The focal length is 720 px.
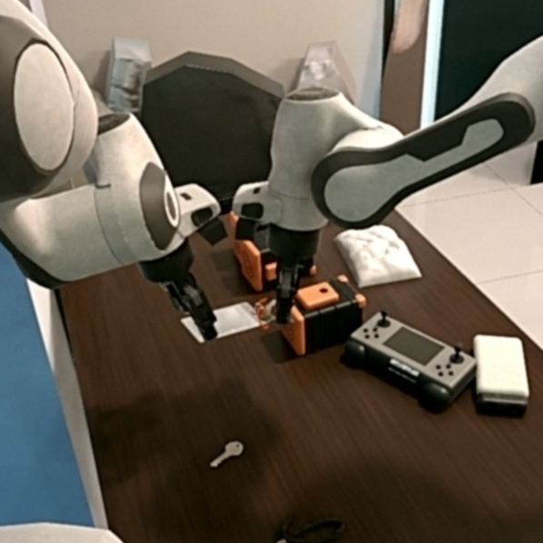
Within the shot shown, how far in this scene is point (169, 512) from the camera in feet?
3.156

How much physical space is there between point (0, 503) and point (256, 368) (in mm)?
567

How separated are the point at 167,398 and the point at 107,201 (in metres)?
0.476

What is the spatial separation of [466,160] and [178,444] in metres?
0.584

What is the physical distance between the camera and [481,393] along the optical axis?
3.550ft

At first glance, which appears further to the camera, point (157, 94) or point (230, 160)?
point (230, 160)

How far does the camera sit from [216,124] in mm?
2527

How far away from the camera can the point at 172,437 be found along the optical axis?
3.514 ft

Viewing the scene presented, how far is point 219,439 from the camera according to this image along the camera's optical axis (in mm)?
1064

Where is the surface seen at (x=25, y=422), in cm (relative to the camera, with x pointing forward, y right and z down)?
(124.2, -42.4, 26.1)

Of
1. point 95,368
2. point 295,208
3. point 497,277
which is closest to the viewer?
point 295,208

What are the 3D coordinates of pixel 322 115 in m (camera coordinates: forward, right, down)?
(0.881, 0.062, -0.192)

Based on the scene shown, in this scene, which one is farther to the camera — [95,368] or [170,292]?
[95,368]

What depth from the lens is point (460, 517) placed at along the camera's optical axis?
933 mm

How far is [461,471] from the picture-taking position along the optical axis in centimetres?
99.2

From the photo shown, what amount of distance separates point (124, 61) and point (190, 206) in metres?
1.909

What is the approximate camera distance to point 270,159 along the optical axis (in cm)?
265.6
